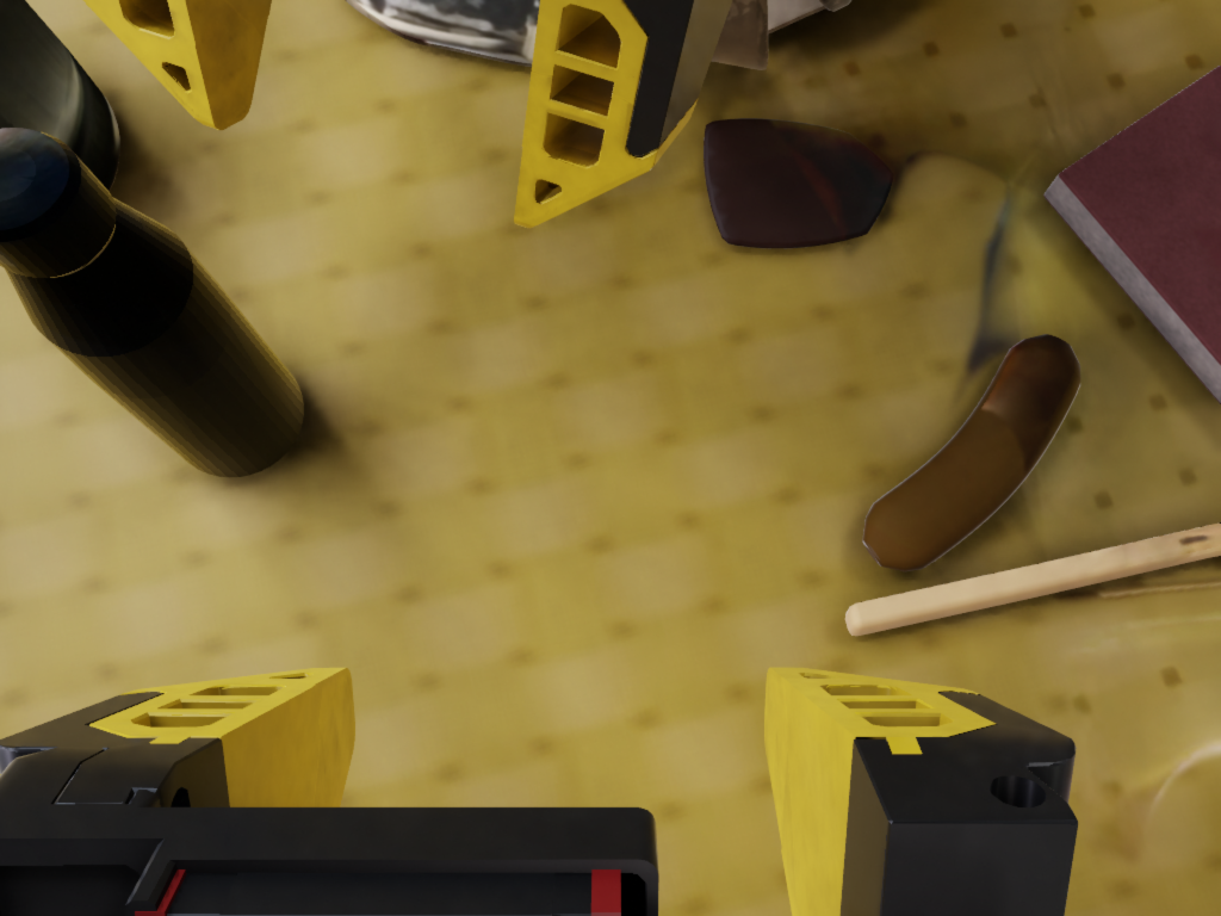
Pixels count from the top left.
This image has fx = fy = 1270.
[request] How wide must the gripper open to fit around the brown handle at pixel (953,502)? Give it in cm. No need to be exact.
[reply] I'd estimate 2 centimetres.
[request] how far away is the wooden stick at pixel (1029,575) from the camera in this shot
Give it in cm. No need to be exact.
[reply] Looks like 30 centimetres.
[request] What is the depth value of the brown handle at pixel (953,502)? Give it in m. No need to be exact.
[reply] The brown handle at pixel (953,502) sits about 0.30 metres away.
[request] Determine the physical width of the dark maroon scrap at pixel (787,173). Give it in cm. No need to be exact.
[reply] Just about 5 centimetres.
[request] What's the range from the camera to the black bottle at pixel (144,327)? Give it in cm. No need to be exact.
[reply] 24 centimetres or so.
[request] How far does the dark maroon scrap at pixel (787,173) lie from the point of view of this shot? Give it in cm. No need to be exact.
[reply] 34 centimetres from the camera.
